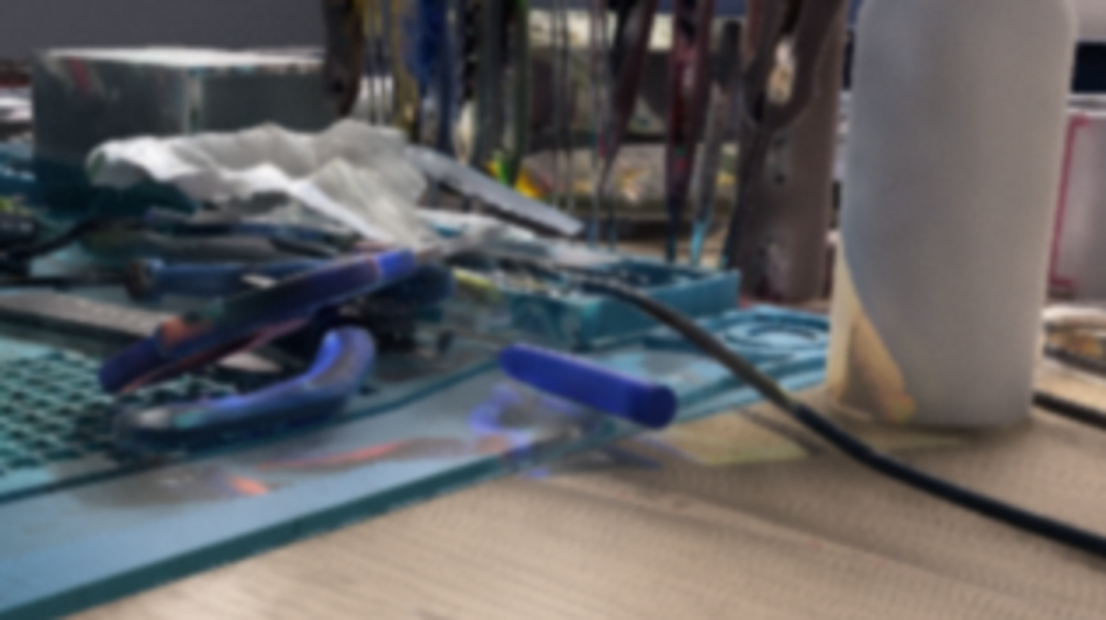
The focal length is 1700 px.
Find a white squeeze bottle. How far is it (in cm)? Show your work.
Position in the image: (950, 194)
Edge pixels: (843, 180), (1056, 200)
Size in pixels = √((1056 − 843)² + (200 − 180)²) = 214 px
Actual size ≈ 4.1 cm
Depth = focal length × actual size ÷ size in pixels = 1700 × 4.1 ÷ 214 = 32.6 cm
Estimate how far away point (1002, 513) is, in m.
0.286
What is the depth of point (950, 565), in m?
0.267
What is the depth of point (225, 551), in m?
0.258
